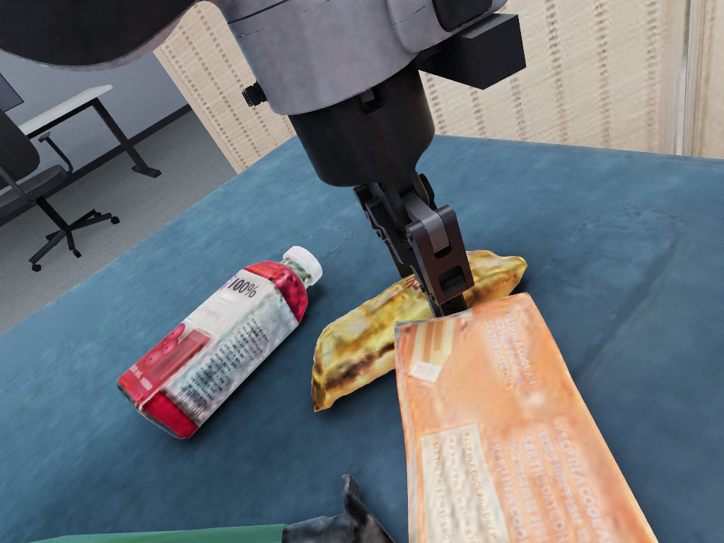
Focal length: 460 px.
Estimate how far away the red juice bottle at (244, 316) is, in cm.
35.8
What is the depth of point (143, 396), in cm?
32.2
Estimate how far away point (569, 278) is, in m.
0.333
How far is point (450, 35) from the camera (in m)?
0.222
